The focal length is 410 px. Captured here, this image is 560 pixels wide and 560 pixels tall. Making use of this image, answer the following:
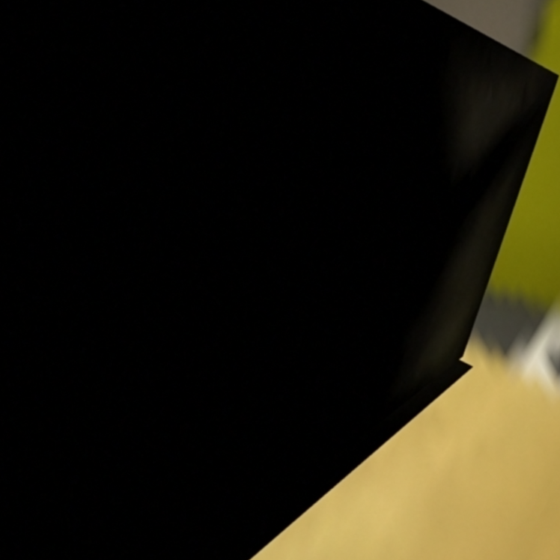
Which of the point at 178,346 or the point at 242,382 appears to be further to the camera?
the point at 242,382

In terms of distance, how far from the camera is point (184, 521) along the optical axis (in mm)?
1996

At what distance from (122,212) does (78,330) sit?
0.390m

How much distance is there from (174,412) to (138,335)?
437 mm

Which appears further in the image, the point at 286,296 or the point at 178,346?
the point at 286,296

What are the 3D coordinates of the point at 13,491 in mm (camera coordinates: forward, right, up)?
(1291, -847, -672)

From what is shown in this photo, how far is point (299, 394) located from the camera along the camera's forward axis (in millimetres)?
2337

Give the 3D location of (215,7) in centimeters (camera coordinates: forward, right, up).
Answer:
(119.0, -18.7, 79.9)

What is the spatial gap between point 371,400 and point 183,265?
2.239 m

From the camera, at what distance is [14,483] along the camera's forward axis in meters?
1.284

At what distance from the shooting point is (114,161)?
1.145 metres

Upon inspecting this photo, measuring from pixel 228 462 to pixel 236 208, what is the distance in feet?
4.359

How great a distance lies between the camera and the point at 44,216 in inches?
42.11

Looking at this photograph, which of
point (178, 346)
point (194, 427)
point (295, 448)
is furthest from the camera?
point (295, 448)

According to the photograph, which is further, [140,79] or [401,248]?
[401,248]

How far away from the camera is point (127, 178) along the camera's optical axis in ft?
3.899

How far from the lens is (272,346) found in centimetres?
198.5

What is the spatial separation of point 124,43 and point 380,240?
1680 mm

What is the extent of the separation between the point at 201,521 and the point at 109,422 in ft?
3.271

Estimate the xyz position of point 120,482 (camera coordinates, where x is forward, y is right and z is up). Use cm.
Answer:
(160.1, -62.9, -79.8)

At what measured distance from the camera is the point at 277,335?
6.510ft

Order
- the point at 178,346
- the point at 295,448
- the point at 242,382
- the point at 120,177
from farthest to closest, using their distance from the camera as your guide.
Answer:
1. the point at 295,448
2. the point at 242,382
3. the point at 178,346
4. the point at 120,177

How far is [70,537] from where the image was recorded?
5.006ft
